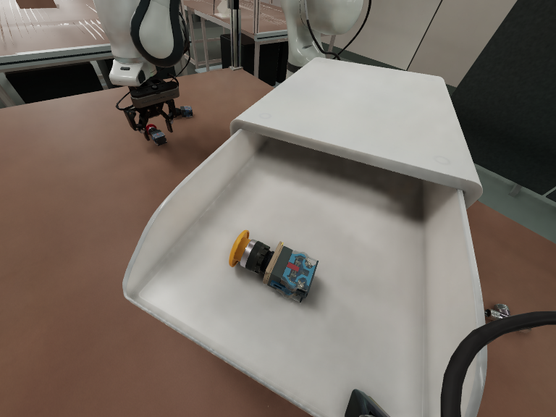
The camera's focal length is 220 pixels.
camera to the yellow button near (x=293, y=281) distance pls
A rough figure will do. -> ~19 cm
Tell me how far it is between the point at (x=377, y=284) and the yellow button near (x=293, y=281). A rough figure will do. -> ~9 cm
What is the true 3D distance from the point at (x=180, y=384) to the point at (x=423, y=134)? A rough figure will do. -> ~48 cm
